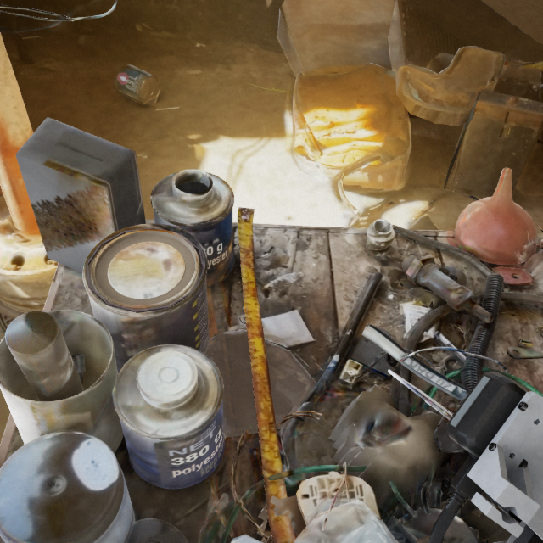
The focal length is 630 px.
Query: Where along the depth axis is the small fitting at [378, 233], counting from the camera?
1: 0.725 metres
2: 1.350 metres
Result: 1
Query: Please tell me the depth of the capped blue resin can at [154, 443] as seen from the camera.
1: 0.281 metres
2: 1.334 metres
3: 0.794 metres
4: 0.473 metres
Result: 4
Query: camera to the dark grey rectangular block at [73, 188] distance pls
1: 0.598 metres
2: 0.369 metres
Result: 1
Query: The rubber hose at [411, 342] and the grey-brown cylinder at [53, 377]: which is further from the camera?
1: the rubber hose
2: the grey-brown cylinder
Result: 1
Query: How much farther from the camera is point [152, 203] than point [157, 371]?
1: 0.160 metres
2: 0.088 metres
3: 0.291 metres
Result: 1
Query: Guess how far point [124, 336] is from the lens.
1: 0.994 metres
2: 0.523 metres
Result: 2
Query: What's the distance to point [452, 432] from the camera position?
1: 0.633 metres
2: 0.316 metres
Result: 2
